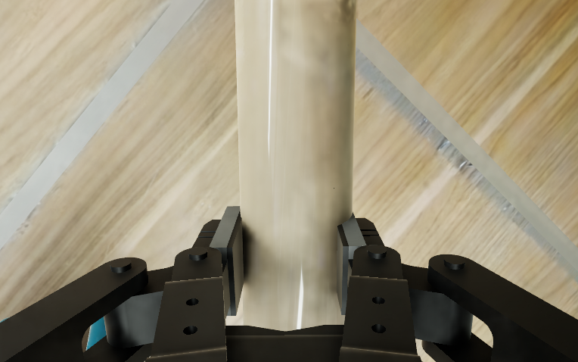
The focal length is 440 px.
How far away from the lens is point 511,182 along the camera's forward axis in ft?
1.345

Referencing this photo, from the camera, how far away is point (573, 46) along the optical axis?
39.6 centimetres

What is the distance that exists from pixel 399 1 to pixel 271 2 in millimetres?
282

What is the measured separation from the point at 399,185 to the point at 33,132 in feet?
1.006

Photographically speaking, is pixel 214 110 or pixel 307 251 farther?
pixel 214 110

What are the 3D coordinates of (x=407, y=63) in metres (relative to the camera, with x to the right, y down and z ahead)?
(0.102, -0.100, 0.376)

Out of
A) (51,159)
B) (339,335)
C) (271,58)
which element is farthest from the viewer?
(51,159)

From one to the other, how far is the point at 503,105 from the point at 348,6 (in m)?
0.322

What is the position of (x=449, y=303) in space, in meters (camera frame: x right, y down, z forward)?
(0.039, 0.029, 0.105)

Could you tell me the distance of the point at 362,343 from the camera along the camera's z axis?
7.2 centimetres

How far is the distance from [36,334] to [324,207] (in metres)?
0.079

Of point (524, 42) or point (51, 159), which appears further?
point (524, 42)

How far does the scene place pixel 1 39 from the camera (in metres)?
0.327

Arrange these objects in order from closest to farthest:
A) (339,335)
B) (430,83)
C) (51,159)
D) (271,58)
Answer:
(339,335)
(271,58)
(51,159)
(430,83)

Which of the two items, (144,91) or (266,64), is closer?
(266,64)

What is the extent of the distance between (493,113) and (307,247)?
32.9cm

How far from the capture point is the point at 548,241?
42.7 cm

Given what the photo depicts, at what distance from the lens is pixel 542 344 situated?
0.263 feet

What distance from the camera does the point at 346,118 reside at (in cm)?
13.3

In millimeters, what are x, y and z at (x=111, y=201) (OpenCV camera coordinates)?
(-146, 16, 359)

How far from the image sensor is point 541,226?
423mm

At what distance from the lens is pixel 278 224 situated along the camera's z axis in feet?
0.431

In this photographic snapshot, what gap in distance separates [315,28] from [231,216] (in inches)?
2.53
